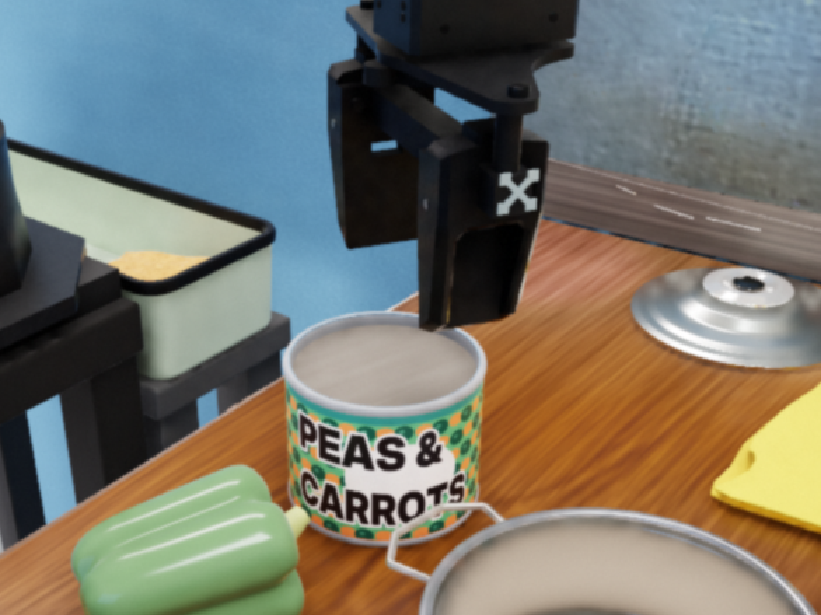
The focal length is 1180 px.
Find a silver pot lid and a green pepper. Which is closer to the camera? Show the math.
Silver pot lid: at (816, 332), depth ~ 47.2 cm
Green pepper: at (240, 586), depth ~ 32.0 cm
Depths: 32.0 < 47.2
Closer to the camera: green pepper
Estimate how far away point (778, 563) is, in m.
0.362
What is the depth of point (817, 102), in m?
0.495
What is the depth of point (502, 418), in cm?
43.8
